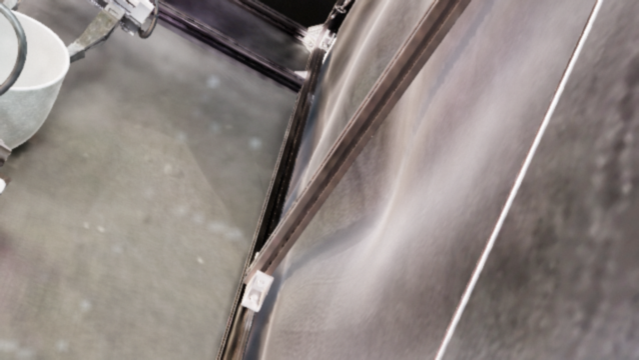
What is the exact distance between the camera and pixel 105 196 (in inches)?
26.50

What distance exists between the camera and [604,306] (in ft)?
0.738

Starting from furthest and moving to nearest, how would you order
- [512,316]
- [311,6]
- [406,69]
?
[311,6], [406,69], [512,316]

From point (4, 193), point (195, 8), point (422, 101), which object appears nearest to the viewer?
point (422, 101)

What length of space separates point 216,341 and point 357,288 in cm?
20.9

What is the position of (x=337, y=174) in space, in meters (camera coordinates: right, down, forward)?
(0.016, -0.005, 0.559)

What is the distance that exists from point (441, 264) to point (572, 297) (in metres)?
0.099

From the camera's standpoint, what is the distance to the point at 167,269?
2.122 ft

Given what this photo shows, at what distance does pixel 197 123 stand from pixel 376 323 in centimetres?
50.7

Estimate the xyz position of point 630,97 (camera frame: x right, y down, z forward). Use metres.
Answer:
(0.121, -0.032, 0.246)

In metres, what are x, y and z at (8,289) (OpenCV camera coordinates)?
(-0.270, 0.095, 0.550)

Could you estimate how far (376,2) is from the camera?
3.079ft

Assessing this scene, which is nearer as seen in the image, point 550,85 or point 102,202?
point 550,85

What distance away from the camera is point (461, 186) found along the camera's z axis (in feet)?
1.169

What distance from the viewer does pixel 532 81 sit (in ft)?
1.075

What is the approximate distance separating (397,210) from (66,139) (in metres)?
0.410

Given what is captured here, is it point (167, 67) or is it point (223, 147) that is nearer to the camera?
point (223, 147)

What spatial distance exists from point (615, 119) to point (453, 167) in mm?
146

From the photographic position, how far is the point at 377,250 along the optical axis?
19.00 inches

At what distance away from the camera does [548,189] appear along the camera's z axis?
27.2cm

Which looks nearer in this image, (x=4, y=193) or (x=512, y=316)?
(x=512, y=316)

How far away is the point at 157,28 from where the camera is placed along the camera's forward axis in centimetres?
93.4

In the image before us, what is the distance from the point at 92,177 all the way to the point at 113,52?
0.784 ft
